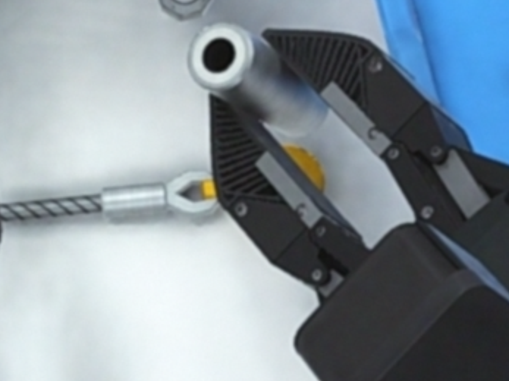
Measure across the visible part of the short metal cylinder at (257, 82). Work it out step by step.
Physical span ≈ 2.3 cm
Endpoints: (242, 109), (275, 51)
Span in pixels = √((275 - 242)² + (109 - 51)²) = 67 px
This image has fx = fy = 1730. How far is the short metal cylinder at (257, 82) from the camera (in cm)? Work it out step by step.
Depth = focal length × physical span / span in pixels = 1730 × 2.3 / 67 = 59.4 cm
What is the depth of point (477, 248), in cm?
49.5
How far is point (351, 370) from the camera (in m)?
0.39
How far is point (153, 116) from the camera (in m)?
0.76
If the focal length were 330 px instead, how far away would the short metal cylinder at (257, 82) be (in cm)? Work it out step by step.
Depth = focal length × physical span / span in pixels = 330 × 2.3 / 67 = 11.3 cm
